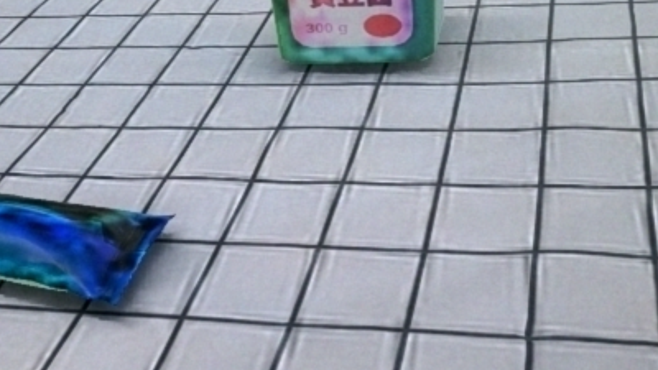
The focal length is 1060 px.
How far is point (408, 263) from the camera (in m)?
0.37
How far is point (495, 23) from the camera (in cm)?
53.8
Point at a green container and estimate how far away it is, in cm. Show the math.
Pixel: (336, 17)
Opposite edges: (273, 17), (443, 3)
Span in pixels = sqrt((443 - 273)**2 + (17 - 3)**2) = 171 px
Real span ~ 8.2 cm
Distance from the camera = focal length * real span / span in pixels = 1060 * 8.2 / 171 = 50.8 cm
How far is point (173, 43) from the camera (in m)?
0.57
